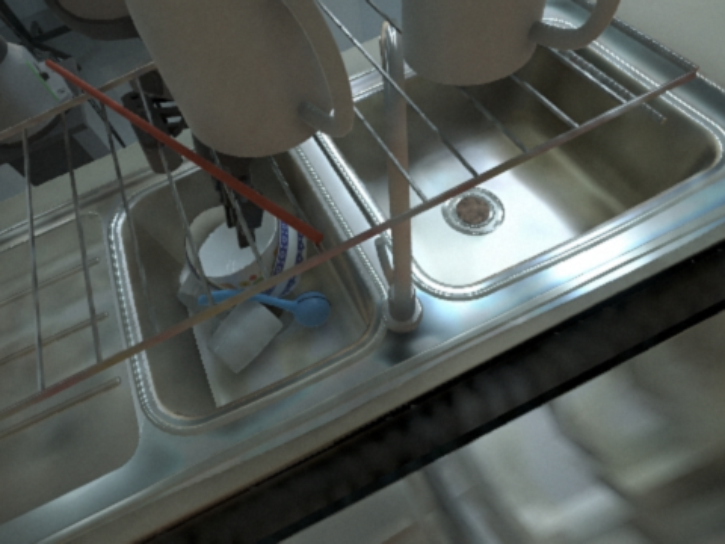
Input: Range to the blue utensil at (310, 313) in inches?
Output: 25.6 inches
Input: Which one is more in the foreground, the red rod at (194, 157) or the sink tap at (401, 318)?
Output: the red rod
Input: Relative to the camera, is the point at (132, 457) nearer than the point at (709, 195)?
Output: yes
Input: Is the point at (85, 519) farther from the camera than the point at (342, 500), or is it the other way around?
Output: the point at (342, 500)
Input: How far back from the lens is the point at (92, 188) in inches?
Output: 26.8 inches
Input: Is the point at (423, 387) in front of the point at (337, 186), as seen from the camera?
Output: yes
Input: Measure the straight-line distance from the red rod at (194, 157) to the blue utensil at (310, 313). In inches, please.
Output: 17.5 inches
